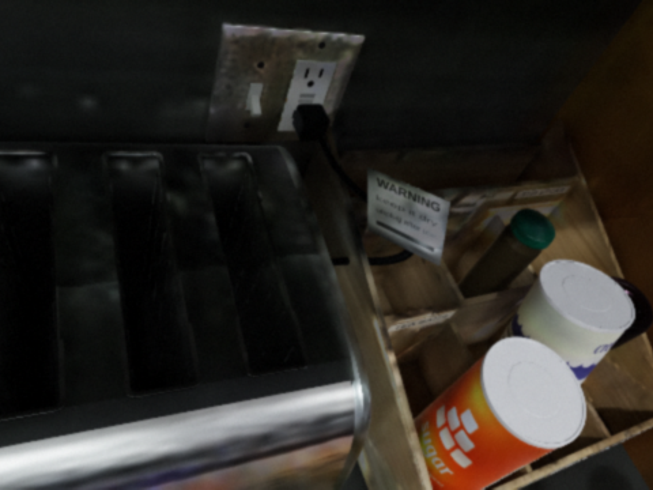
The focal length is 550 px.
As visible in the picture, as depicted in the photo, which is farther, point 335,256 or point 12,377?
point 335,256

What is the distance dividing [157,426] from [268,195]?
16.2cm

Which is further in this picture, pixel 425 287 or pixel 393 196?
pixel 425 287

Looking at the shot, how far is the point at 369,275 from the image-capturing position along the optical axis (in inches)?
17.17

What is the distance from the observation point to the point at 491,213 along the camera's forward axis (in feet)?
1.843

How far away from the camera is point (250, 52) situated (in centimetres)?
40.4

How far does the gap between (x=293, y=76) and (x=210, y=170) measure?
4.28 inches

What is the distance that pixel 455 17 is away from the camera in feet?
1.466

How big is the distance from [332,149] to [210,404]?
255mm

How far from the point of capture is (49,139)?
0.416 meters

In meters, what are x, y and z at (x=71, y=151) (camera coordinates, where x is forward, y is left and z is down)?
(0.347, 0.156, -0.057)

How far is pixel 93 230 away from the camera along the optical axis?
1.025 feet

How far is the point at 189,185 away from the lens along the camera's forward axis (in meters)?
0.352

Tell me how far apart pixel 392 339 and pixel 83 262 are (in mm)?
274

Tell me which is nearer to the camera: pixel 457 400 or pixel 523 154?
pixel 457 400

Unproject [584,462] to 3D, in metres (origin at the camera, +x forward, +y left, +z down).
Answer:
(0.555, -0.267, 0.225)

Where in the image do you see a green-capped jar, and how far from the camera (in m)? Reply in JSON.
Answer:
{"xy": [509, 257], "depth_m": 0.474}

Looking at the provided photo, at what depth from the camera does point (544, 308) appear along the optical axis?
41.3 cm
